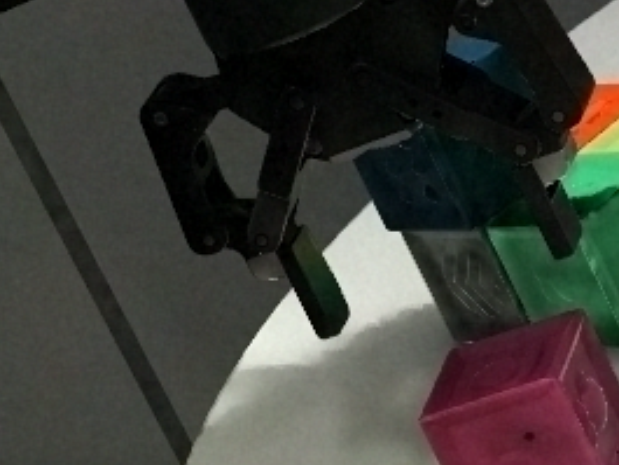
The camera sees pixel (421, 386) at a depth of 1.72 meters.
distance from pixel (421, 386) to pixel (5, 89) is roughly 0.92 meters
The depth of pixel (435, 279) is 1.73 meters.
